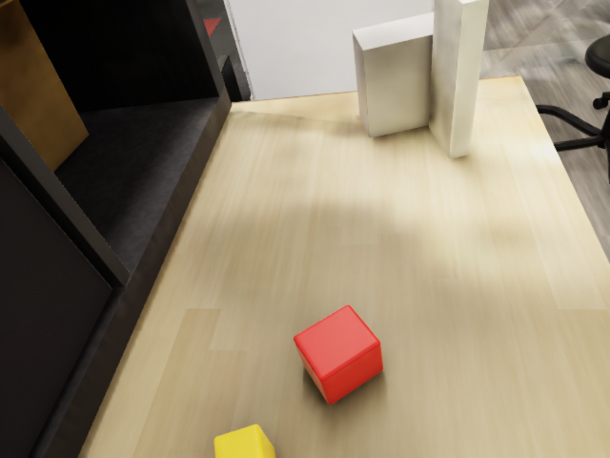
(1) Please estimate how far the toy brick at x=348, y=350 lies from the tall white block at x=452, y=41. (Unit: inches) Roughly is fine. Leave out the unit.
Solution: 13
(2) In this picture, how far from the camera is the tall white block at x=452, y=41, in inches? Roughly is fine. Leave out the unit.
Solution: 17
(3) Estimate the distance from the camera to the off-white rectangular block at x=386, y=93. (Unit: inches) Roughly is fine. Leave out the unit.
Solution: 21
